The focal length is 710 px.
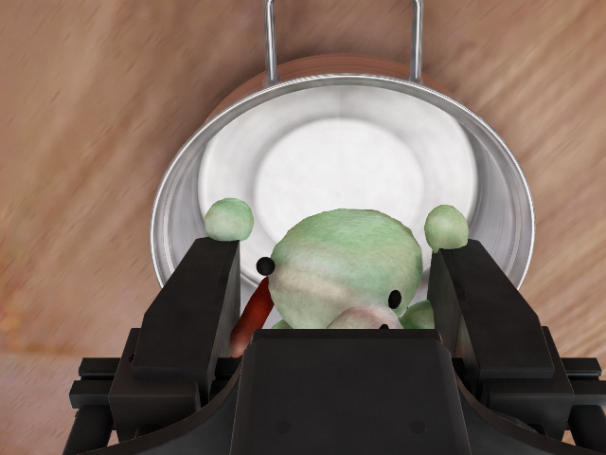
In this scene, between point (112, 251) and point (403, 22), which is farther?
point (112, 251)

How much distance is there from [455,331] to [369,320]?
0.68 inches

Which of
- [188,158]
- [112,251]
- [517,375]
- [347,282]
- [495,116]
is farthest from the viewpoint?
[112,251]

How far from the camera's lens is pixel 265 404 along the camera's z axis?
0.286 feet

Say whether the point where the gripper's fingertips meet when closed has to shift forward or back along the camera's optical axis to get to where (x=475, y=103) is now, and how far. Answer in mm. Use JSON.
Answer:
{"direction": "forward", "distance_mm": 23}

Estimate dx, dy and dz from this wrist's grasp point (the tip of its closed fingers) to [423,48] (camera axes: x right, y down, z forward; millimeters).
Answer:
(24, -55, 14)

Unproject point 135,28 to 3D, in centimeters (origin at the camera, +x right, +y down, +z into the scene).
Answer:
(-4.3, -5.1, 18.5)

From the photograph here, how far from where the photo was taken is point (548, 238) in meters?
0.221

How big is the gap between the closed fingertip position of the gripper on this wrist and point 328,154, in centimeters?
4.1

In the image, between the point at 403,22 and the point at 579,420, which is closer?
the point at 579,420

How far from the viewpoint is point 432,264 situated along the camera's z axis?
0.166m

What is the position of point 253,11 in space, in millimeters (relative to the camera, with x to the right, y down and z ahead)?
(-13, -55, 182)

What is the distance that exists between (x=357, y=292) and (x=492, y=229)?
0.073 meters

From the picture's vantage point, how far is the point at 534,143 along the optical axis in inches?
7.98

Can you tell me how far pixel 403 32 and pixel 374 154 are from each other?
1.39 inches

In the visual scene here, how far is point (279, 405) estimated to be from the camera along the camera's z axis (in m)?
0.087

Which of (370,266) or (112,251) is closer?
(370,266)

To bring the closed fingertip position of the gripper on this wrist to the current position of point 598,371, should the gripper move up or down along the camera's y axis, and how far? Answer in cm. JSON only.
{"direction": "down", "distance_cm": 1.9}

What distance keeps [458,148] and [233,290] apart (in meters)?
0.082

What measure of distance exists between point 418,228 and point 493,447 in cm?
11.3

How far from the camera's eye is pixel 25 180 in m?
0.211

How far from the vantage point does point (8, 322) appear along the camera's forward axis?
0.242 m

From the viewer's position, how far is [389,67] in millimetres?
176

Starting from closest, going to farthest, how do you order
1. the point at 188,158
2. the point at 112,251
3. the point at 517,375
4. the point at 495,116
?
the point at 517,375 → the point at 188,158 → the point at 495,116 → the point at 112,251

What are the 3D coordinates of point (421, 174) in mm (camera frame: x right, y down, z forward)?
(35, -15, 206)

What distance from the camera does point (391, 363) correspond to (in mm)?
93
